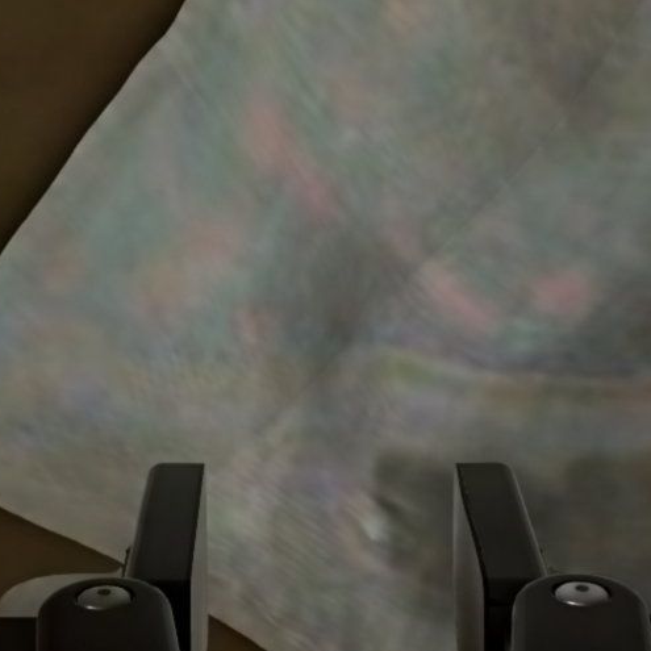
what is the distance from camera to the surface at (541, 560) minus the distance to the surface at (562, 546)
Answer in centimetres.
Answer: -4.6
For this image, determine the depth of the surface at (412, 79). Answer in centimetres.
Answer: 18.6
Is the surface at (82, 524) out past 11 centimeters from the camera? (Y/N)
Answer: Y
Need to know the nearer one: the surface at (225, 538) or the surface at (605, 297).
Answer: surface at (605, 297)
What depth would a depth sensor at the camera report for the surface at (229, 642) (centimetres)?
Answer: 23.3
